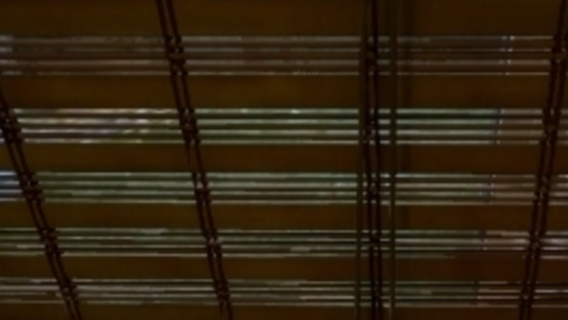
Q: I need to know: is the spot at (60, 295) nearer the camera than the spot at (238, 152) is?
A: no
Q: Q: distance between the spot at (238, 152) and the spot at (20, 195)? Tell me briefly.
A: Approximately 6.9 centimetres.
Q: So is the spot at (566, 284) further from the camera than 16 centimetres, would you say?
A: no
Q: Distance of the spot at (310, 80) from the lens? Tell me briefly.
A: That's 11.6 centimetres.
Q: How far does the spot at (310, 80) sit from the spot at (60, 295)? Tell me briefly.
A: That's roughly 11.4 centimetres.
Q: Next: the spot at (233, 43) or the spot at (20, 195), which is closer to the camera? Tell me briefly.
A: That's the spot at (233, 43).
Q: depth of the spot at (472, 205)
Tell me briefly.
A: 11.7 centimetres or so.
